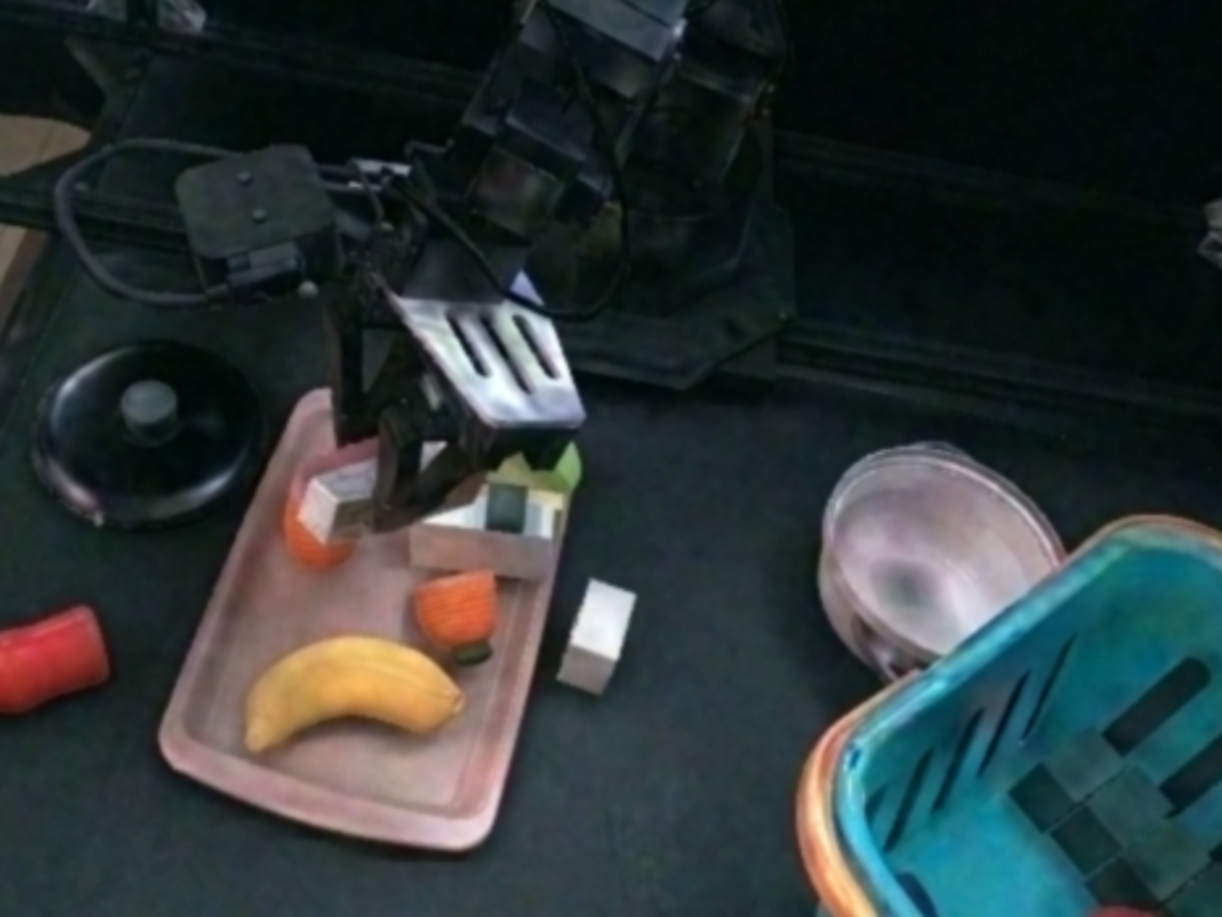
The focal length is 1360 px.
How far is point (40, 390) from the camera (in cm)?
69.7
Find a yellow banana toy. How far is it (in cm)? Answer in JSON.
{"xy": [416, 684], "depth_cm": 58.7}
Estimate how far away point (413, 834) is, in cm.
56.7
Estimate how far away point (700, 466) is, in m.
0.731
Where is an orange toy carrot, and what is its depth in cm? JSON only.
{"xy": [471, 608], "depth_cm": 61.5}
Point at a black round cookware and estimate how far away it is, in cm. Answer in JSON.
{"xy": [153, 411], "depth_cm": 66.3}
